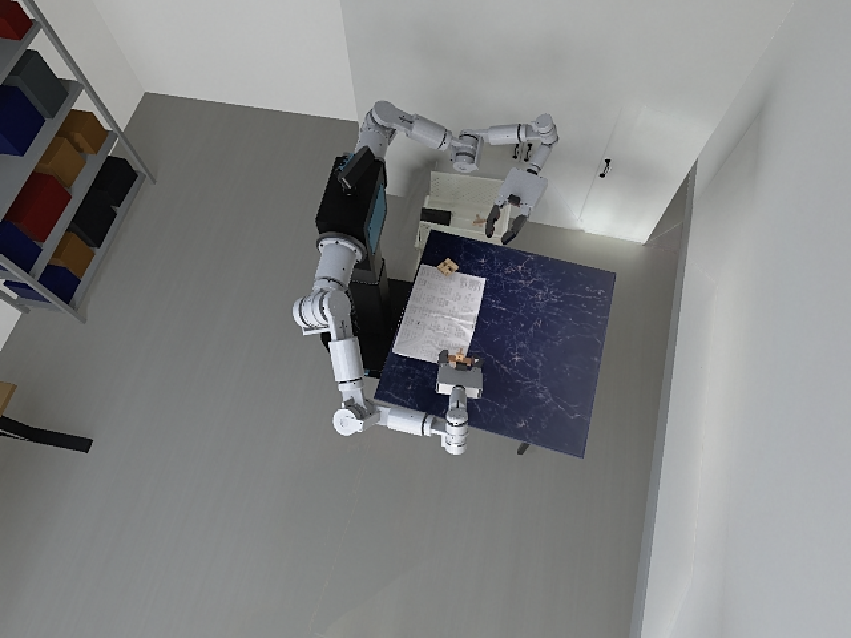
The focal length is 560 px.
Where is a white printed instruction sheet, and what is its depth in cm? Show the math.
Pixel: (444, 326)
Opposite edges: (407, 307), (475, 324)
Size in pixels = sqrt((475 - 407)^2 + (324 - 307)^2) = 70 px
True size ≈ 29.0 cm
Depth = focal length * true size / size in pixels = 560 * 29.0 / 70 = 232.0 cm
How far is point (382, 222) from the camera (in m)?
2.145
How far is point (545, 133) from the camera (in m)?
2.077
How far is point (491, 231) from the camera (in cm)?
211.6
